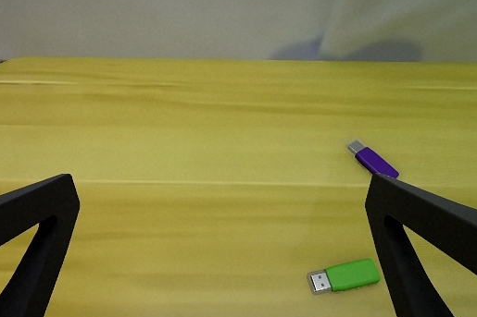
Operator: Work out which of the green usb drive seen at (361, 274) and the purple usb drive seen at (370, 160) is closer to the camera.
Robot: the green usb drive
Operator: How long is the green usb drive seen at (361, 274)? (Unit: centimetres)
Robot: 3.9 centimetres
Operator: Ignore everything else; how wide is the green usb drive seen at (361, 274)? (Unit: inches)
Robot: 0.8 inches
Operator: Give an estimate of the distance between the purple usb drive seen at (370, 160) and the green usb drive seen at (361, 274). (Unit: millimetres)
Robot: 111 millimetres
